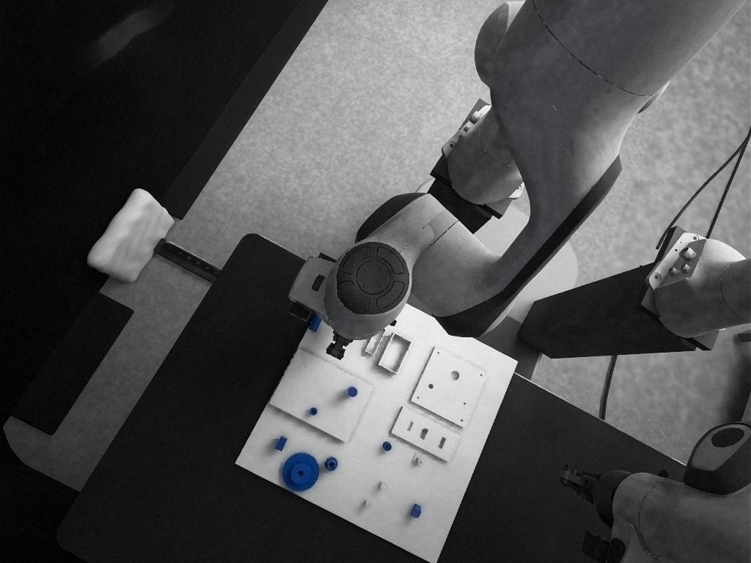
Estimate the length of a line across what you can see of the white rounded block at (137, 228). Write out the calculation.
Real size: about 28.5 cm
Endpoints: (107, 273), (156, 201)
Size in the image = sqrt((156 - 107)^2 + (273 - 201)^2) = 87 px
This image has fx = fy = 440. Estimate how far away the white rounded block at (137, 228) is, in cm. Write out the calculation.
Depth = focal length * real size / size in the image = 440 * 28.5 / 87 = 144.1 cm
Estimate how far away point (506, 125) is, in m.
0.324
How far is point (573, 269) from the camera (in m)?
1.532
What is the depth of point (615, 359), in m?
1.777
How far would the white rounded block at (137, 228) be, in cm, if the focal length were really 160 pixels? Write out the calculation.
Depth = focal length * real size / size in the image = 160 * 28.5 / 87 = 52.4 cm
